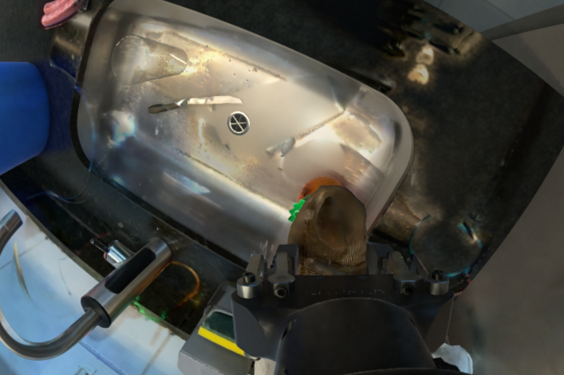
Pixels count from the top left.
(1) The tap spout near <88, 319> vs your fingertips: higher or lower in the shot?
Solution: Lower
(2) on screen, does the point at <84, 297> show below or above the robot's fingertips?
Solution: Below
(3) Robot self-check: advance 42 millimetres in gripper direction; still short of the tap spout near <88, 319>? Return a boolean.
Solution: True
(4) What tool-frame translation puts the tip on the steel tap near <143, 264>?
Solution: 283 millimetres left / 98 millimetres down / 179 millimetres forward
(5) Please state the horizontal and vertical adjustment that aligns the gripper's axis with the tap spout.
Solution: 316 millimetres left / 143 millimetres down
